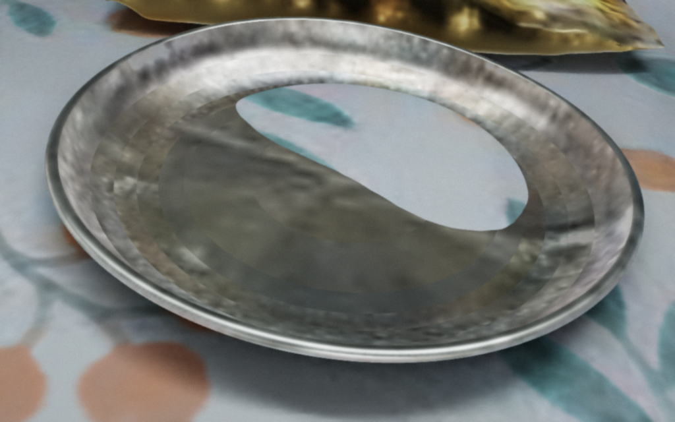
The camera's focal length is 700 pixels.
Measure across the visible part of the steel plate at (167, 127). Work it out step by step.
Real size ≈ 13.3 cm
Opposite edges: (50, 131), (638, 249)
Size in pixels = √((638 − 50)² + (249 − 131)²) = 600 px
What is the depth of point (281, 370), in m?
0.130
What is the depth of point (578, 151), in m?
0.188
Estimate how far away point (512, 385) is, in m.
0.133
